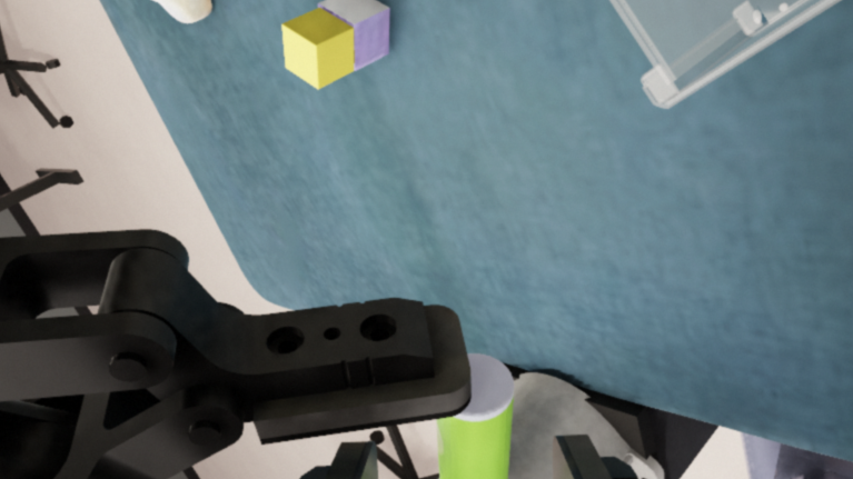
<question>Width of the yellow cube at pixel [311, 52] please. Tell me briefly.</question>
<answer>Roughly 0.048 m.</answer>
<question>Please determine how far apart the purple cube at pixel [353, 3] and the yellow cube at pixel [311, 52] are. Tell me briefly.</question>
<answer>~0.056 m</answer>
